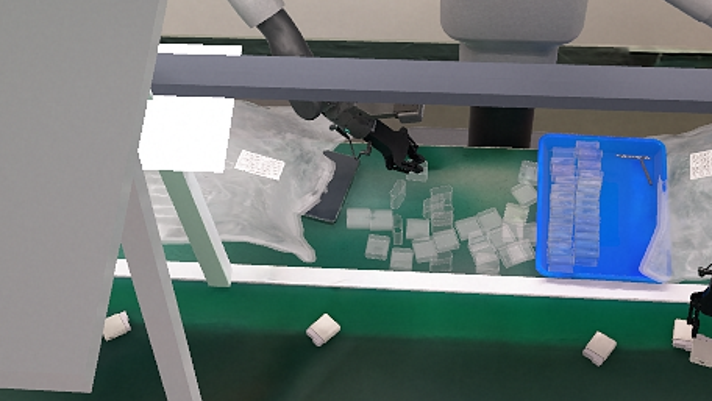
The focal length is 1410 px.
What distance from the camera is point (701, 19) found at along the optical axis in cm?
247.5

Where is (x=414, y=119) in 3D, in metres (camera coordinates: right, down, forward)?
(0.105, -0.146, 2.541)

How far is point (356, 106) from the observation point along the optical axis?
255.9 cm

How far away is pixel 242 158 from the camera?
2.687 meters

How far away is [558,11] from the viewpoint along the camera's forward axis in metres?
2.470

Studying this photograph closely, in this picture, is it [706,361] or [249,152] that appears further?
[249,152]

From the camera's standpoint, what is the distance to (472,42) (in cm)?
256.5

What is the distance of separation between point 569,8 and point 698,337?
616mm

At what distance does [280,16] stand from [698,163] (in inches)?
33.04

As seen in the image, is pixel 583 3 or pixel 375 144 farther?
pixel 375 144

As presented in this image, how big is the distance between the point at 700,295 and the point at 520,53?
1.774 ft

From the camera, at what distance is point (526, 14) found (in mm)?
2482

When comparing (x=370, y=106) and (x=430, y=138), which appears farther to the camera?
(x=430, y=138)

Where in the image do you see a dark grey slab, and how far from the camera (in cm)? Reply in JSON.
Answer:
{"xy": [333, 197], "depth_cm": 273.8}

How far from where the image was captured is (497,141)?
9.332ft

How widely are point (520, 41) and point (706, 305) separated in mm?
566

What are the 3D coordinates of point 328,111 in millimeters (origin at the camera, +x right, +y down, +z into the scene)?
(-50, -163, 2577)

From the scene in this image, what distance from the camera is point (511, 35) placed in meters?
2.528
